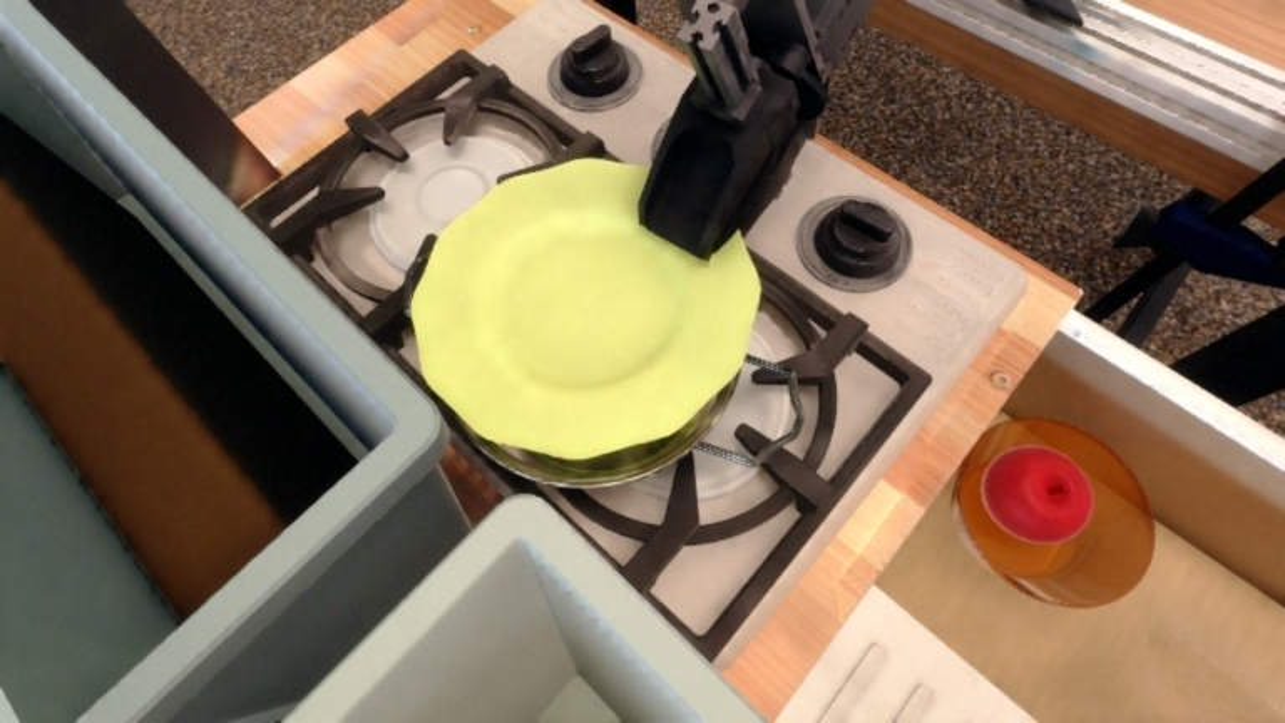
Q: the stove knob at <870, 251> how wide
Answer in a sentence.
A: Width-wise, the stove knob at <870, 251> comes in at 3.5 centimeters.
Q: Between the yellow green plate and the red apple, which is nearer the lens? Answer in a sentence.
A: Between the red apple and the yellow green plate, the one closer to the camera is the yellow green plate.
